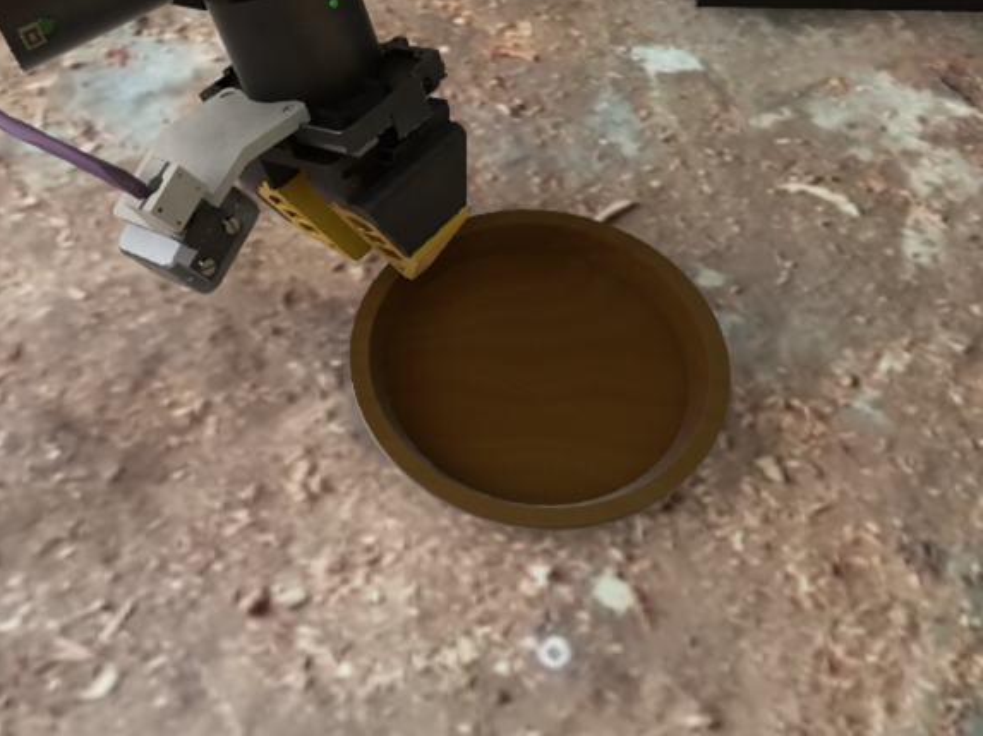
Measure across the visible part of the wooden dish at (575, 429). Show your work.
Physical size ~ 16.1 cm
Edge pixels: (350, 370), (730, 370)
Size in pixels = 730 - 350 = 380 px
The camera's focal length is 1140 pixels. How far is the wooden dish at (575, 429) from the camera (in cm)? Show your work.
Depth = focal length * physical size / size in pixels = 1140 * 16.1 / 380 = 48.3 cm
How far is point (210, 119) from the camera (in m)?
0.44
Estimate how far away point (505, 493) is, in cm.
46.0
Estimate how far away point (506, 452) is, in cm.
47.3
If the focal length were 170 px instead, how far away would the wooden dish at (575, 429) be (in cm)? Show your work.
Depth = focal length * physical size / size in pixels = 170 * 16.1 / 380 = 7.2 cm
